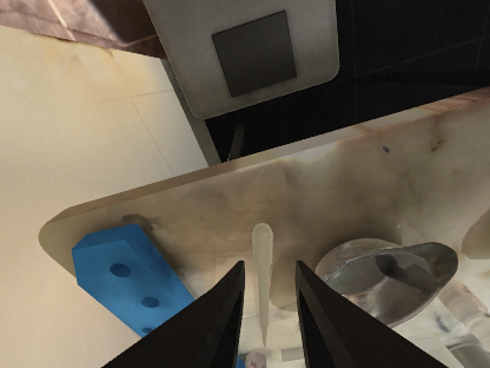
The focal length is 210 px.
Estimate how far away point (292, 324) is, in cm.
20.1
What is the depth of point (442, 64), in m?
0.802
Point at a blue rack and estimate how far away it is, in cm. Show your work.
Location: (121, 273)
Opposite edges: (97, 300), (160, 252)
Size in the image = √((160 − 97)² + (300 − 252)²) = 79 px
Physical size ≈ 5.1 cm
Depth = focal length × physical size / size in the image = 210 × 5.1 / 79 = 13.6 cm
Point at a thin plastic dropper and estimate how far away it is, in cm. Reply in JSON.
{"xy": [260, 238], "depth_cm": 12.4}
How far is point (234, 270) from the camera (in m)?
0.094
